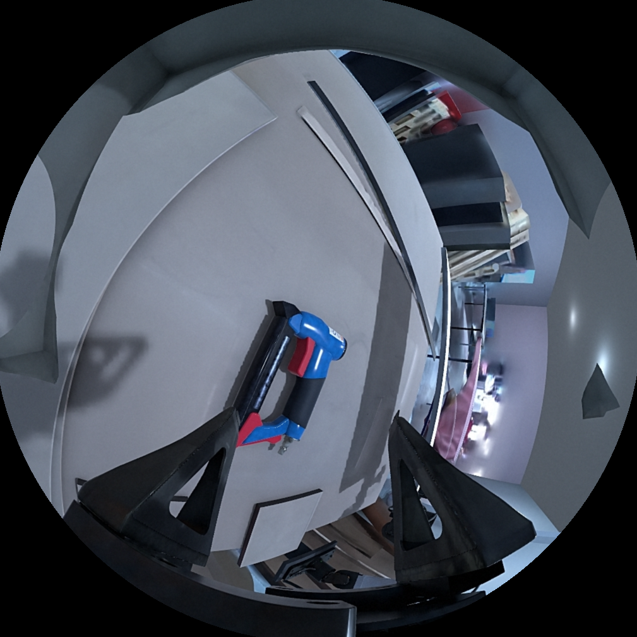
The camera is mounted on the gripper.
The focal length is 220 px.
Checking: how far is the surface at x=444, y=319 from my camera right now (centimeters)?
About 41.1cm.
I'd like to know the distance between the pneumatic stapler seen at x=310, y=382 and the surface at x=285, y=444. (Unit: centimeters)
About 10.5cm.
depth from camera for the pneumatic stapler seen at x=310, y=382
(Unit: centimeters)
About 30.7cm.
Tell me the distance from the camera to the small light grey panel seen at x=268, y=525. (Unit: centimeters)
About 28.0cm.
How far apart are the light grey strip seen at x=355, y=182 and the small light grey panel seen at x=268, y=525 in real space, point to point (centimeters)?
About 70.4cm.
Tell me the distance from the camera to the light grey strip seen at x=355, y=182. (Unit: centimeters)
About 40.9cm.
